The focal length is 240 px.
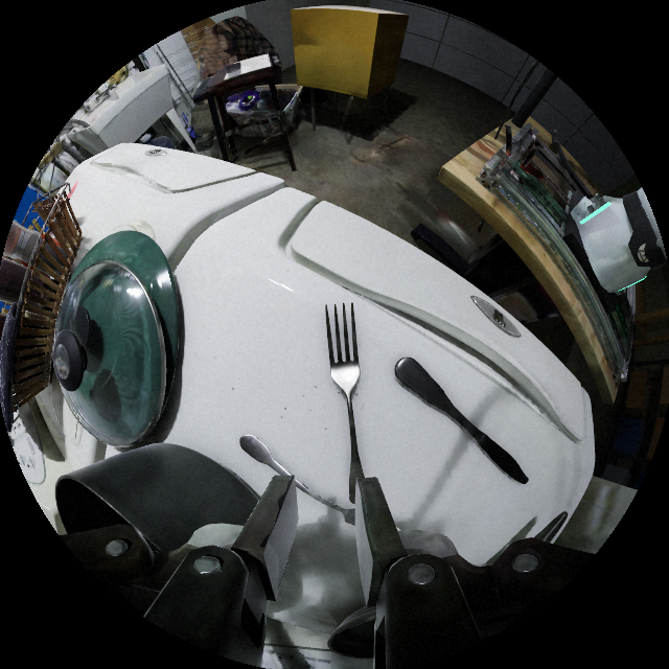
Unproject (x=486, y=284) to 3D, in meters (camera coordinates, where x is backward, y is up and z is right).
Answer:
(-0.873, 0.219, 0.671)

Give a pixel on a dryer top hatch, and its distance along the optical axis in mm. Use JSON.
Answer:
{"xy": [471, 319], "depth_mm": 233}

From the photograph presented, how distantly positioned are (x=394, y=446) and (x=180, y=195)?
0.36 meters

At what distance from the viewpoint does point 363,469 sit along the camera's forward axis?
0.578 ft

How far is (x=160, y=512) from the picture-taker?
0.251ft

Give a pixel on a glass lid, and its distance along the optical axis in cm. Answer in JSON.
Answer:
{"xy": [112, 404], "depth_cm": 13.5}

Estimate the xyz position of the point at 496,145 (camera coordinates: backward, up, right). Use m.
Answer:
(-0.294, 0.394, 0.338)

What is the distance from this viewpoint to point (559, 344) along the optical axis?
44.45 inches

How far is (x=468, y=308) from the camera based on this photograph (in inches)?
9.53

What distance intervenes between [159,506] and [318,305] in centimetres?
18.4

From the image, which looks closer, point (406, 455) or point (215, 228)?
point (406, 455)

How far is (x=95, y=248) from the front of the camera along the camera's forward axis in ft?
0.55

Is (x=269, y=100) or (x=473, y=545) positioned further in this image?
(x=269, y=100)

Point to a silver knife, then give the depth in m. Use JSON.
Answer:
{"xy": [405, 370], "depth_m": 0.179}

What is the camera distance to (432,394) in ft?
0.58

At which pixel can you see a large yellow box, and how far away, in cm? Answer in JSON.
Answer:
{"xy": [368, 76], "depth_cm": 66.5}

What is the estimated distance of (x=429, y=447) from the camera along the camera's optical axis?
17.8 centimetres

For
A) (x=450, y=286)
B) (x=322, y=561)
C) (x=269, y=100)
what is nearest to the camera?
(x=322, y=561)

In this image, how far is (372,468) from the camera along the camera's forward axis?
176mm

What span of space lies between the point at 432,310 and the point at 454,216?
1398mm

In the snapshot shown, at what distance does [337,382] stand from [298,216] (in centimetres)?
19.9

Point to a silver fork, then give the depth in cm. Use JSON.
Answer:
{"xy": [340, 369], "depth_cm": 18.1}
